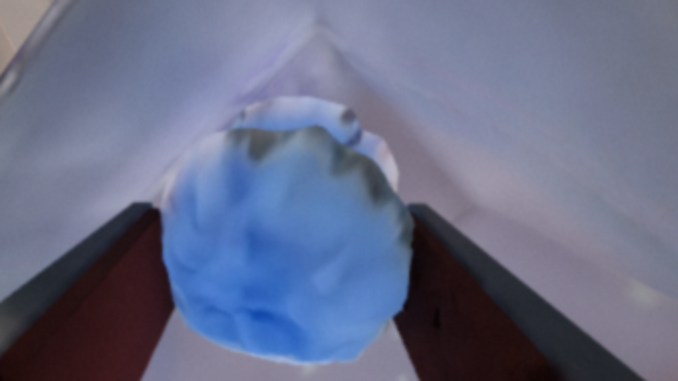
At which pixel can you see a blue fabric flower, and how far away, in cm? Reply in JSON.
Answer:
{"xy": [239, 249], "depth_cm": 6.2}

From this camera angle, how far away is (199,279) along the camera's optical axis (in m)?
0.065

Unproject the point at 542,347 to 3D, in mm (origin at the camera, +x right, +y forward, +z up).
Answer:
(18, 37, -15)

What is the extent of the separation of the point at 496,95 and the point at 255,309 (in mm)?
54

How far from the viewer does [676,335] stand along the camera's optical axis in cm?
5.6

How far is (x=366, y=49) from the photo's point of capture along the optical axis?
0.096 m

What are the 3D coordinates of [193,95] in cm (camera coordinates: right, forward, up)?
(-3.1, 7.9, 1.9)

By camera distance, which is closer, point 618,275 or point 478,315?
point 478,315

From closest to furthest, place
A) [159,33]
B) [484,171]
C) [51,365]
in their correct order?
[51,365] → [159,33] → [484,171]

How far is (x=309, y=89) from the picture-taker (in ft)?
0.384

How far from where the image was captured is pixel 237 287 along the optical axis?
2.55 inches

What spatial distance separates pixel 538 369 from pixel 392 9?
59 mm

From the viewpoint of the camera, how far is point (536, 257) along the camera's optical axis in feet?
0.287

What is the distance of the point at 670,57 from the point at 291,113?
7.3 centimetres

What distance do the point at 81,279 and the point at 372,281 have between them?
42mm

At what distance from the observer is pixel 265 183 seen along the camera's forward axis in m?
0.059

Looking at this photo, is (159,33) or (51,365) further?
(159,33)

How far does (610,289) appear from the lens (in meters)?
0.069
